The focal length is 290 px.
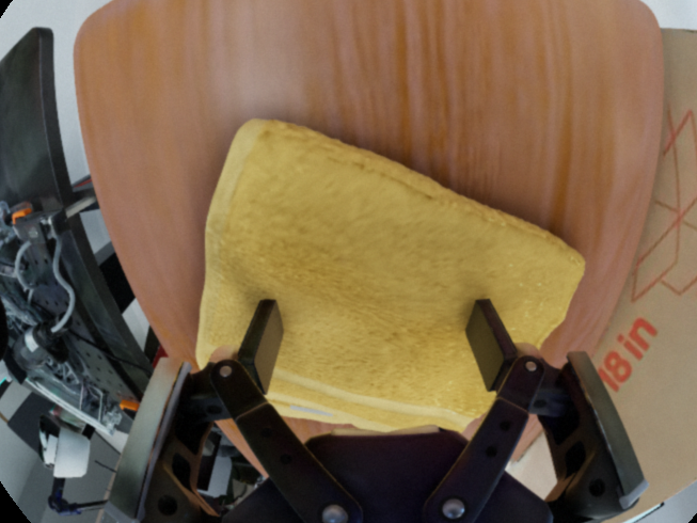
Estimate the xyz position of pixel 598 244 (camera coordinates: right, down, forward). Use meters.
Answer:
(0.148, -0.008, 0.131)

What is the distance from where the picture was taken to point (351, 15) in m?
0.084

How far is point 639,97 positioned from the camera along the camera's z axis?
85 mm

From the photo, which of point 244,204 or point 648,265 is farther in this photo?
point 648,265

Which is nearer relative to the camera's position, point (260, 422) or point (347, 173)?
point (260, 422)

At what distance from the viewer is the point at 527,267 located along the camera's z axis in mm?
114

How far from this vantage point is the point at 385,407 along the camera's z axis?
163mm

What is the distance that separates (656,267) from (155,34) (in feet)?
1.088

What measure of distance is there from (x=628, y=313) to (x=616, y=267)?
66mm

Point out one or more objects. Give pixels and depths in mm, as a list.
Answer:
- grey cable (34, 316): 209 mm

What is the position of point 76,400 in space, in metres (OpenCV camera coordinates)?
(-0.399, 0.208, 0.266)

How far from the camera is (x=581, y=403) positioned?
6.5 centimetres

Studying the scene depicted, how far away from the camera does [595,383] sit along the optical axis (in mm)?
66

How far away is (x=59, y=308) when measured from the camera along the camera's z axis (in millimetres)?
211

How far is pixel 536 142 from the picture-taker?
0.347 ft

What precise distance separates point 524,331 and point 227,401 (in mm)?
140

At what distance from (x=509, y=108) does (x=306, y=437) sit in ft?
0.905

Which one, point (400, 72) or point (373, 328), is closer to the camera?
point (400, 72)
